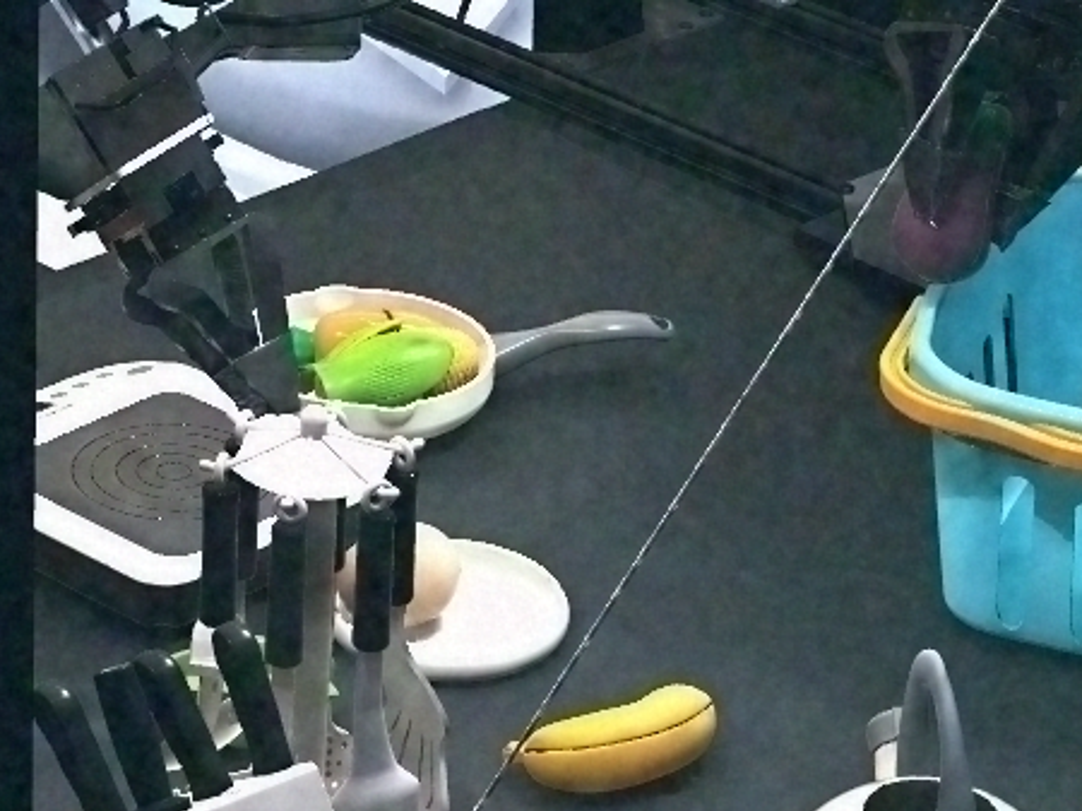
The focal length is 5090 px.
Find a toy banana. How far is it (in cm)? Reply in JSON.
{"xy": [657, 744], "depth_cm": 202.5}
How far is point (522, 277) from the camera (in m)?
2.443
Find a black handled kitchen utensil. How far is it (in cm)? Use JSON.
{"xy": [287, 581], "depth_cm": 184.3}
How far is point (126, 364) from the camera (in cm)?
228.7
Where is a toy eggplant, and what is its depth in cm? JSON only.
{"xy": [938, 251], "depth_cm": 210.9}
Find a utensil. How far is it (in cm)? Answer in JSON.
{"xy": [371, 792], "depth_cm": 189.8}
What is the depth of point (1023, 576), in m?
2.204
